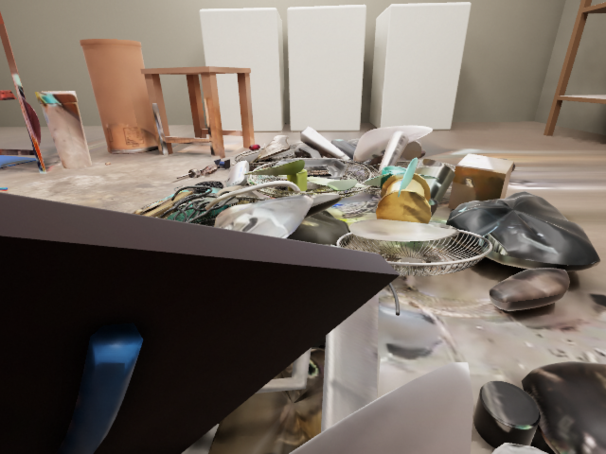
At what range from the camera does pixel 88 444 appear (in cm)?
8.4

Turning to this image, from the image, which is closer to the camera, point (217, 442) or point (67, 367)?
point (67, 367)

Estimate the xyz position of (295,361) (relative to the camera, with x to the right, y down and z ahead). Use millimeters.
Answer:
(-7, 137, 333)

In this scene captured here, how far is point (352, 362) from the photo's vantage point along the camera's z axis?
0.274m

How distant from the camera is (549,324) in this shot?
55.9cm

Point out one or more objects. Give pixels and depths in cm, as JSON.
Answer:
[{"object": "black bag", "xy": [520, 224], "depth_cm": 68.5}, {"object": "low wooden table", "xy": [208, 84], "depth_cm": 162.6}]

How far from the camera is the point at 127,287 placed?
2.54 inches

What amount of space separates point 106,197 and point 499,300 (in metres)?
1.279

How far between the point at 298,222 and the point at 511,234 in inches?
17.51

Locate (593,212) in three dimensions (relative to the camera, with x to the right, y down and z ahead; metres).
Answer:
(0.900, -0.046, 1.015)

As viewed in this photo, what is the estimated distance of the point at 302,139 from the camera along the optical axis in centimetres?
150.2

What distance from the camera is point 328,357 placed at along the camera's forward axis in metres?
0.276

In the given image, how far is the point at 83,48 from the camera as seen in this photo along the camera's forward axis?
5.749 feet

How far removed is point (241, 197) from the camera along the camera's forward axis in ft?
3.181

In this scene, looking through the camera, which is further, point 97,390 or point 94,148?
point 94,148

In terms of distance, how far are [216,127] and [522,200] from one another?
4.666 ft

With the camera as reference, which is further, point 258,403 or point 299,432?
point 258,403

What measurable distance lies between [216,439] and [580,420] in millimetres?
374
